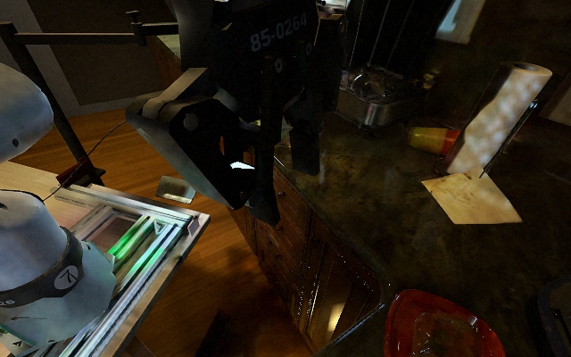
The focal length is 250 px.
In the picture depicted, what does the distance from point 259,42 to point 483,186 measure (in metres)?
0.701

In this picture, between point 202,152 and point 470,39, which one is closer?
point 202,152

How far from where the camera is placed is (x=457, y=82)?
0.821 metres

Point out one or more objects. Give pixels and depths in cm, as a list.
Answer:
- paper towel roll [503,117]: 53.3 cm
- paper napkin [492,203]: 58.7 cm
- drawer [287,265]: 98.2 cm
- dark brown cabinetry [291,298]: 105.7 cm

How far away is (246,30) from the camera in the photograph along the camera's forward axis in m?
0.098

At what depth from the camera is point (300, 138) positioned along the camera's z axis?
0.183m

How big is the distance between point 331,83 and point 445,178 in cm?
61.2

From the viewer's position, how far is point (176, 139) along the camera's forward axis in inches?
3.26

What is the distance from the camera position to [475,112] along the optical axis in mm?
578

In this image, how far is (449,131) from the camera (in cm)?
71.9

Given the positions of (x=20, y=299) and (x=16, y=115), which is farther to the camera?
(x=20, y=299)

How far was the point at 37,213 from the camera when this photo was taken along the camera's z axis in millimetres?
332

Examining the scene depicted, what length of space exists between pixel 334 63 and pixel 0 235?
0.407 m

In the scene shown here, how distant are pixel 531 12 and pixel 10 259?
3.700ft

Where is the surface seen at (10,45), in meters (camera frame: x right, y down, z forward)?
(-0.596, -0.287, 0.549)

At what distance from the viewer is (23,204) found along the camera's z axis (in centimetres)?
32.4

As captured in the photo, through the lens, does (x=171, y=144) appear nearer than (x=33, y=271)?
Yes

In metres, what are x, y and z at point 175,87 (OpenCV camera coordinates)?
(-0.040, -0.034, 0.093)
